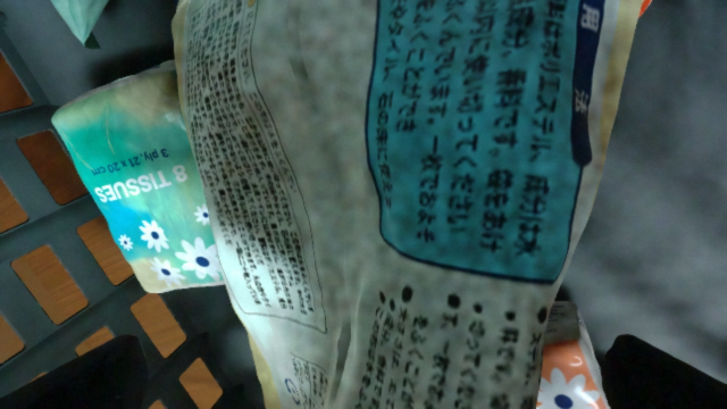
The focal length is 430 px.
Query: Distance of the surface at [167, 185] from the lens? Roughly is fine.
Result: about 0.14 m
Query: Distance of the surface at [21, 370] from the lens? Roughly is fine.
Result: about 0.14 m
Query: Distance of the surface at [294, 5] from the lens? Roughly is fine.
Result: about 0.08 m
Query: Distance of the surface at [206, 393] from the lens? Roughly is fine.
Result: about 0.29 m
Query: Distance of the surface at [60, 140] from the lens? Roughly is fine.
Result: about 0.16 m
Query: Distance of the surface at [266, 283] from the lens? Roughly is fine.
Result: about 0.11 m
